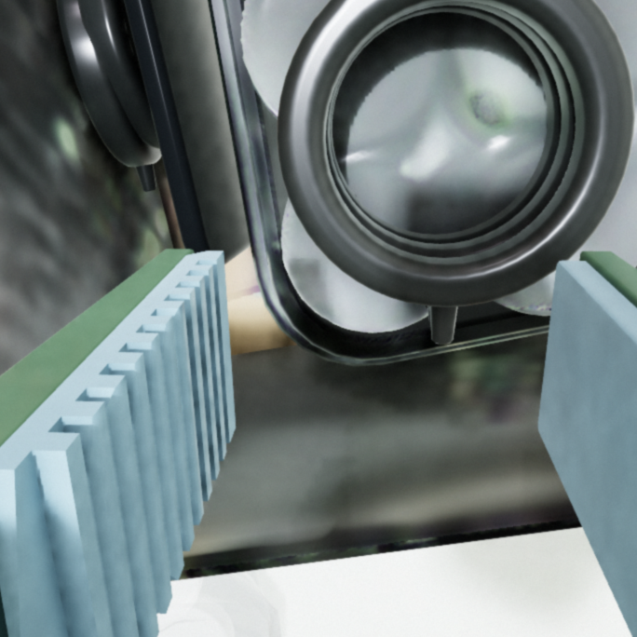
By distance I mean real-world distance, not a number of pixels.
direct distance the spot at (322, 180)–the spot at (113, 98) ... 8 centimeters.
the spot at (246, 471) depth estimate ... 16 centimeters.
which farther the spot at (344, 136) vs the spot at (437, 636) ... The spot at (437, 636).
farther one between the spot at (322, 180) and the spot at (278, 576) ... The spot at (278, 576).
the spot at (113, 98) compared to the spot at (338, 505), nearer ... The spot at (338, 505).
